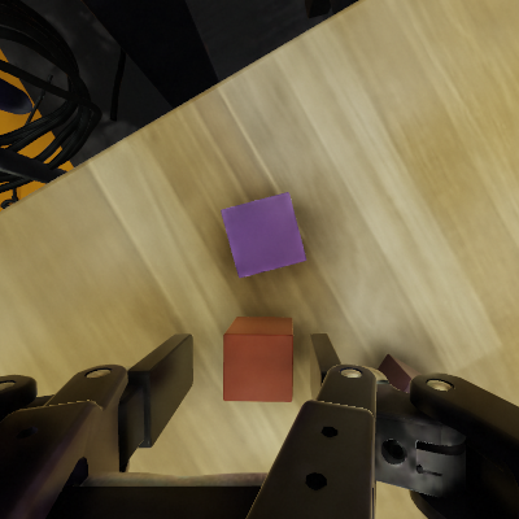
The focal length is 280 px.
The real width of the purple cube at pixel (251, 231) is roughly 2.5 cm.
